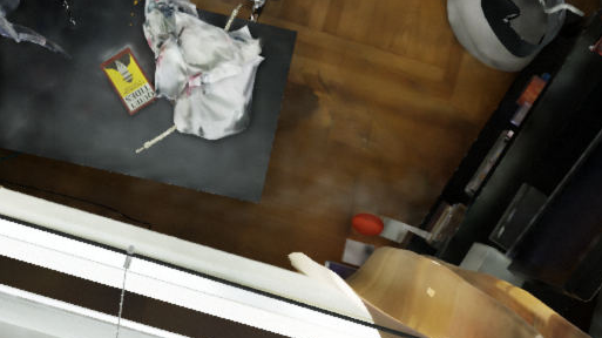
What width must the gripper clear to close on the yellow book near x=123, y=72? Answer in m. A rough figure will do.
Answer: Maybe 0.1 meters.
Give an estimate of the distance between the yellow book near x=123, y=72 and the crumpled white cloth near x=215, y=108. Answer in m. A rough figure will do.
Answer: About 0.3 meters apart.
Along whichever side is longest, how long is the yellow book near x=123, y=72? Answer in m. A rough figure will do.
Answer: It's about 0.2 meters long.
Depth to the crumpled white cloth near x=215, y=108, please. Answer in m. A rough figure will do.
Answer: Roughly 3.5 meters from the viewpoint.
The yellow book near x=123, y=72 — depth? Answer in m. A rough figure will do.
Answer: I'd estimate 3.5 meters.
